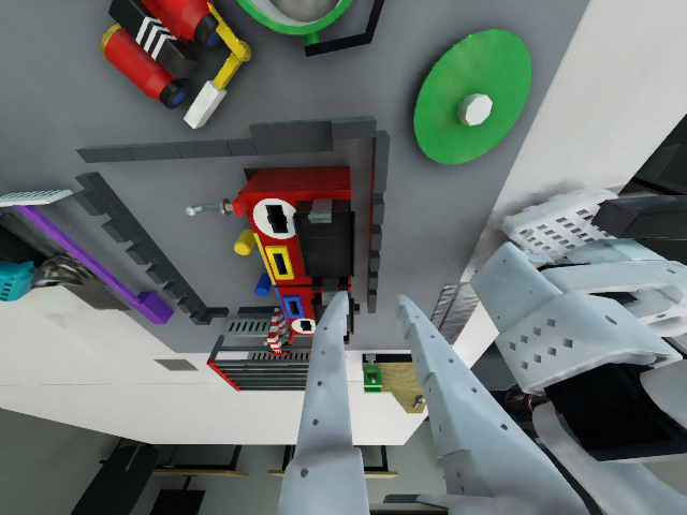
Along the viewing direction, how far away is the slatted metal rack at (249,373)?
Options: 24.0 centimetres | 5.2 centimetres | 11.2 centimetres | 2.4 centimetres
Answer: 24.0 centimetres
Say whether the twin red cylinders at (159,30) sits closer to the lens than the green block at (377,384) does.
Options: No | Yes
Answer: Yes
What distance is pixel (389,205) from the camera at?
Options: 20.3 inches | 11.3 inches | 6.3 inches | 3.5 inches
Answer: 6.3 inches
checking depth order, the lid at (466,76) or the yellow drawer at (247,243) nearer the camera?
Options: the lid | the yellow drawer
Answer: the lid
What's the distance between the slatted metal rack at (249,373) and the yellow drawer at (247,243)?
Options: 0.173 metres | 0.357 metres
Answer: 0.173 metres
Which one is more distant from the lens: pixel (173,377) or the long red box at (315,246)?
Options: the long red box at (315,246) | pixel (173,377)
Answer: pixel (173,377)
